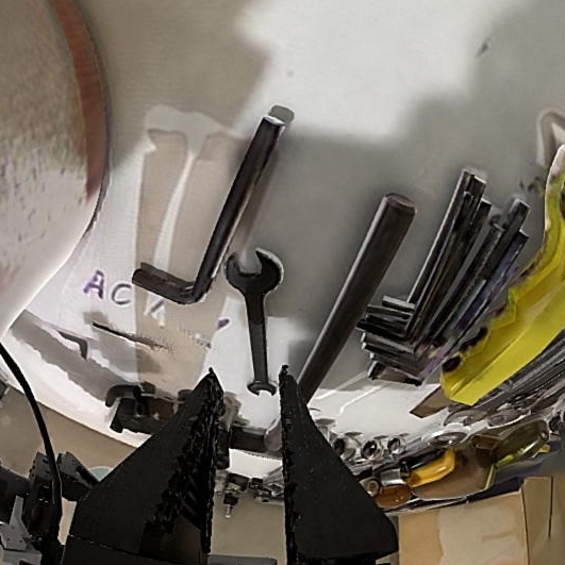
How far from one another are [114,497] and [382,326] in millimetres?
115

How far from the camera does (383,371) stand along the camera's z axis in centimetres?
15.3

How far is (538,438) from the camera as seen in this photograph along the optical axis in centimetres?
16.7

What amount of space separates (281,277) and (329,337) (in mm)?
34

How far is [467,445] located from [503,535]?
182 mm

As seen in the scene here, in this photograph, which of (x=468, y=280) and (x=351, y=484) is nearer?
(x=351, y=484)

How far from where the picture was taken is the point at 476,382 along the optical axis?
0.107 metres

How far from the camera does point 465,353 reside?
0.108 m

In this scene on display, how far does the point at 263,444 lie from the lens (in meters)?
0.232

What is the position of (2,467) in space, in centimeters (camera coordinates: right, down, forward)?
(-23.3, 14.8, 14.0)

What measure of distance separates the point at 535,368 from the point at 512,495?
0.272 meters

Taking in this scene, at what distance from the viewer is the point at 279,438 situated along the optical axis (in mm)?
212

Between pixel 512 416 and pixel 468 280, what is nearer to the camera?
pixel 468 280

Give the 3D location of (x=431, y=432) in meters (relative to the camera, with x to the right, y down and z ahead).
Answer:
(0.121, 0.118, 0.203)

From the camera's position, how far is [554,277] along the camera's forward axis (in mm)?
68

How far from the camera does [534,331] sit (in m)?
0.083

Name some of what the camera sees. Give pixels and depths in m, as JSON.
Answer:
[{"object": "open end wrench", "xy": [270, 279], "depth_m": 0.122}, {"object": "hex key", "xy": [435, 327], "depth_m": 0.116}]

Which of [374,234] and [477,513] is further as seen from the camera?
[477,513]
